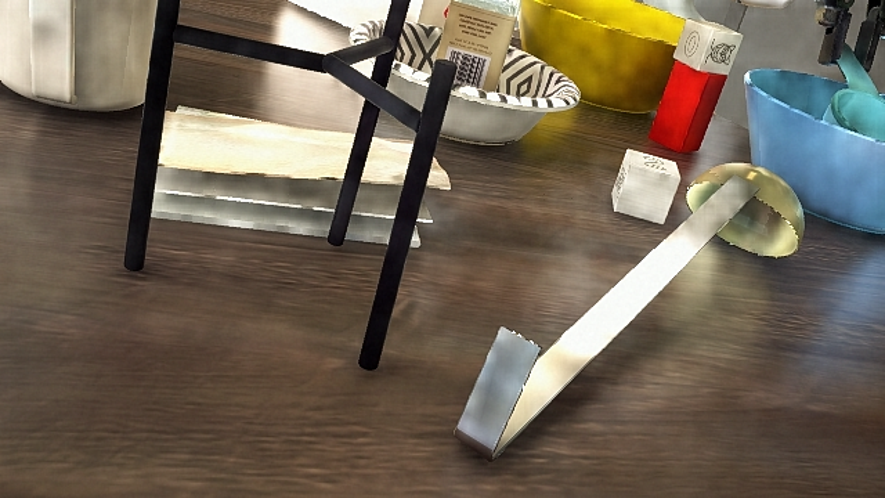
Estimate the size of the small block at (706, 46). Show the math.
Actual span ≈ 4.1 cm
Endpoints: (680, 37), (735, 57)
Apparent span = √((735 − 680)² + (57 − 37)²) = 59 px
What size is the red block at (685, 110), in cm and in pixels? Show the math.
Actual span ≈ 5.8 cm
Endpoints: (671, 149), (700, 72)
Apparent span = √((700 − 671)² + (149 − 72)²) = 82 px
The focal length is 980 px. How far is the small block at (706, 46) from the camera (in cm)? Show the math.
Depth = focal length × actual span ÷ apparent span = 980 × 4.1 ÷ 59 = 68.1 cm
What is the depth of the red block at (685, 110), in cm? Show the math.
Depth = focal length × actual span ÷ apparent span = 980 × 5.8 ÷ 82 = 69.3 cm
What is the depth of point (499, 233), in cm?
48.6
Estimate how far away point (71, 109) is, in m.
0.488
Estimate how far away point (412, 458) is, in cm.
30.4
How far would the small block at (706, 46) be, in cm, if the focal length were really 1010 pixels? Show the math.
Depth = focal length × actual span ÷ apparent span = 1010 × 4.1 ÷ 59 = 70.2 cm
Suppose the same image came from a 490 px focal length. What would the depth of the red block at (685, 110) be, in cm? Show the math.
Depth = focal length × actual span ÷ apparent span = 490 × 5.8 ÷ 82 = 34.7 cm
